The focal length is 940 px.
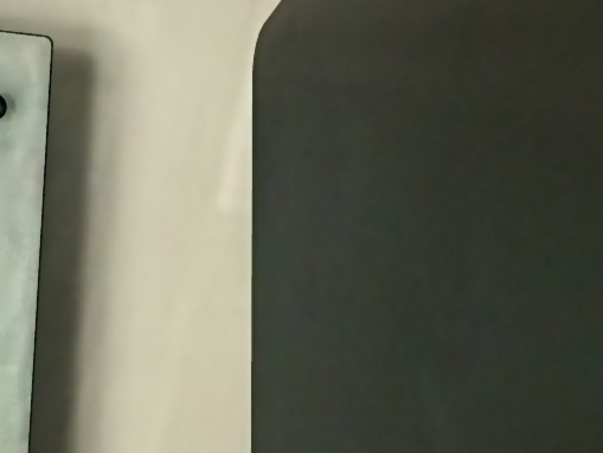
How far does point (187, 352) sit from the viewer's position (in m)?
0.873

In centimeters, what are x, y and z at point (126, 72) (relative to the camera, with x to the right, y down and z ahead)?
(-14.9, -13.1, 81.1)

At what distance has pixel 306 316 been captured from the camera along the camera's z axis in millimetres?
355

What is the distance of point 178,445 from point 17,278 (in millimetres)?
227

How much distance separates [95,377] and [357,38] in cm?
60.2

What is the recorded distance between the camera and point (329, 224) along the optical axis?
336mm

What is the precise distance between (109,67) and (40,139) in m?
0.090

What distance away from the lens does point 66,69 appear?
79.6cm

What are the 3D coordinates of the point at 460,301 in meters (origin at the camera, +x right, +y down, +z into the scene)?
(0.041, 0.019, 0.239)

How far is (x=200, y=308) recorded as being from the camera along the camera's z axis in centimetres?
86.9

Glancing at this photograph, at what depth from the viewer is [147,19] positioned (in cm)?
80.9

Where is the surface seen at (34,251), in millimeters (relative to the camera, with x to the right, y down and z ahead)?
(-217, 21, 778)

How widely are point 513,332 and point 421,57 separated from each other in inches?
3.66

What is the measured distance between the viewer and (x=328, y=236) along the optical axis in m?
0.336

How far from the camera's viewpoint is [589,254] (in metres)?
0.188

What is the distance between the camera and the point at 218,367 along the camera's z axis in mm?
884
